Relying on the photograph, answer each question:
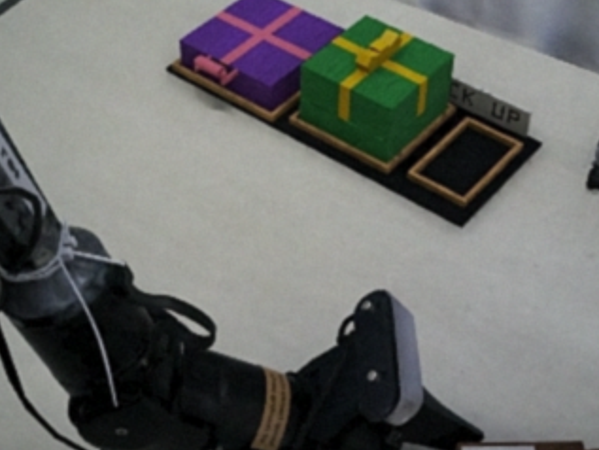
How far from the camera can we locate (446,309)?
0.796 meters

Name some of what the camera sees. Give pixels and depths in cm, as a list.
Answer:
- cube (373, 51): 87.7 cm
- tray (437, 155): 90.2 cm

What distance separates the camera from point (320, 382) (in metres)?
0.602

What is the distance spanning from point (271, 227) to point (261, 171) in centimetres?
6.5

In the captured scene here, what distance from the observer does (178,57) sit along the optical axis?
1001 millimetres

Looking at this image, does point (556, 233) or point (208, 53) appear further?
point (208, 53)

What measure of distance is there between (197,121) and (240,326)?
8.94 inches

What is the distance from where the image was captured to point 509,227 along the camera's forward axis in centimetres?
85.4

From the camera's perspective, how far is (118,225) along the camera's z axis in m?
0.851

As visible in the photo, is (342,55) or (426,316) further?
(342,55)

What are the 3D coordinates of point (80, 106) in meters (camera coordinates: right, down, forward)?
(-0.191, -0.103, 0.951)

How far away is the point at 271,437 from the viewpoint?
0.592 meters

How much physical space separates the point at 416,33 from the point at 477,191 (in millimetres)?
224

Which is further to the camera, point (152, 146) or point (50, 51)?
point (50, 51)

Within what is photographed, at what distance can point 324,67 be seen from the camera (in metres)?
0.883

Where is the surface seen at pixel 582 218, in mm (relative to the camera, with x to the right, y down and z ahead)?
(219, -5, 862)

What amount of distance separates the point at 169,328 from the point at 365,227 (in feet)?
1.036

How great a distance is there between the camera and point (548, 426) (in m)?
0.728
